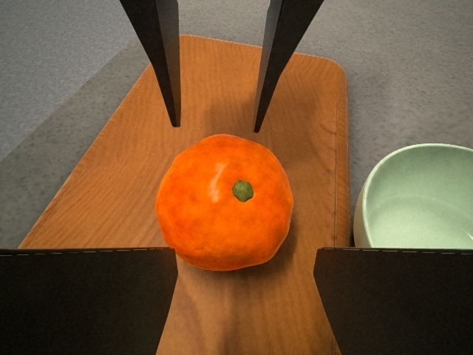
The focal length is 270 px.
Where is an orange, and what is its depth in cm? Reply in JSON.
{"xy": [221, 188], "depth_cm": 11.4}
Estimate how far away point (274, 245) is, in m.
0.127
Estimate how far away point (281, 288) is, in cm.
16.4
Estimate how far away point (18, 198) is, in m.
0.210
